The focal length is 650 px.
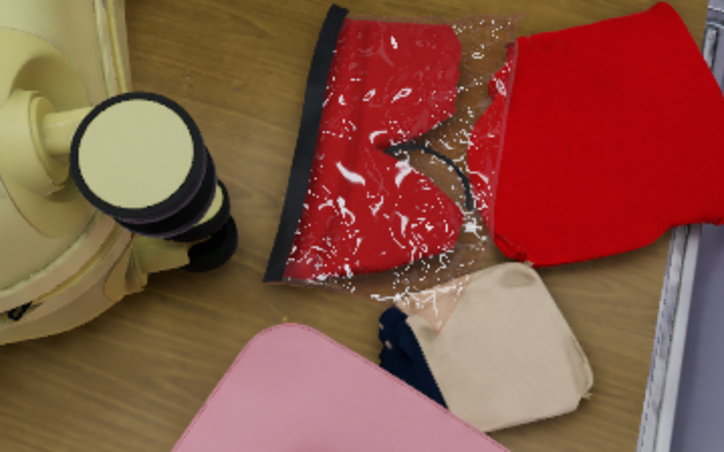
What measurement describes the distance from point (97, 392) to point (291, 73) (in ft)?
0.948

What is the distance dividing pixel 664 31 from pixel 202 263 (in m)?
0.430

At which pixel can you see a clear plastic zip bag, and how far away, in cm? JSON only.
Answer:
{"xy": [430, 85], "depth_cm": 50.0}

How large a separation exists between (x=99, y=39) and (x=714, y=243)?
49.8cm

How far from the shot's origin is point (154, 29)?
547mm

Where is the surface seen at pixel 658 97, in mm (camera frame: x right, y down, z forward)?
(239, -104, 540)

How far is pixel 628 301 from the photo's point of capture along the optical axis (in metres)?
0.484

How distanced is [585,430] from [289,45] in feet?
1.231

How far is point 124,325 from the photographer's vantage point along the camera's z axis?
0.452m

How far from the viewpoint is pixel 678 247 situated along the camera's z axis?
0.523 metres

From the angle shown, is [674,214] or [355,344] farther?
[674,214]

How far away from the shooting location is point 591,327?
475 millimetres

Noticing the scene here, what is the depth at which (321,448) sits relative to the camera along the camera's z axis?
29.9 cm

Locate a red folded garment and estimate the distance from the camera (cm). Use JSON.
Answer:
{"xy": [638, 144], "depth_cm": 52.2}

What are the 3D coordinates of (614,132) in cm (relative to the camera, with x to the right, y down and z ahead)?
(19.8, -7.5, 52.5)

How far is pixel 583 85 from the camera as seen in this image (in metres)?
0.541

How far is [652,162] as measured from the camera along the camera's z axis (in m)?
0.517

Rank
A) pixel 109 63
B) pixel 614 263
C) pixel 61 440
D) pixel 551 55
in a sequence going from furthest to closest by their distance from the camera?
1. pixel 551 55
2. pixel 614 263
3. pixel 61 440
4. pixel 109 63
